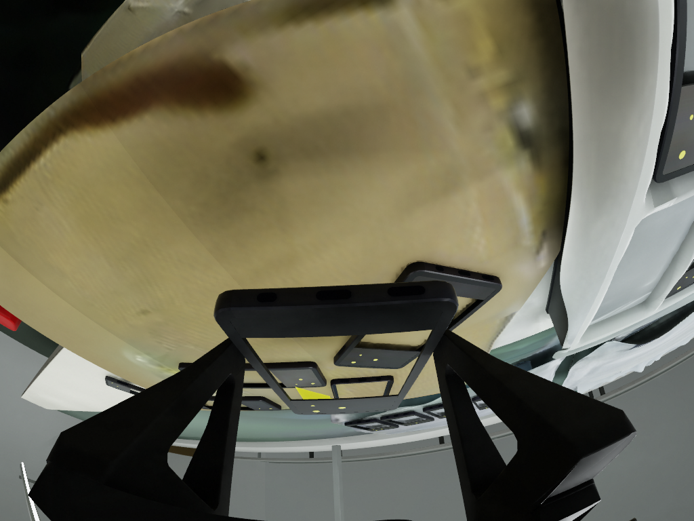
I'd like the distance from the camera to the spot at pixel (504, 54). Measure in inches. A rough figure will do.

3 in

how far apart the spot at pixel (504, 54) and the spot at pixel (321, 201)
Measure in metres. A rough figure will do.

0.10 m

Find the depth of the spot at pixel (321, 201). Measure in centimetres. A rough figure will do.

14 cm

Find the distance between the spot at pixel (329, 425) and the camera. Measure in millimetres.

861 mm

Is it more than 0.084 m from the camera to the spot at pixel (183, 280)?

Yes

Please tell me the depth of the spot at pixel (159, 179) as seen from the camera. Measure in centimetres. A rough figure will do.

12 cm

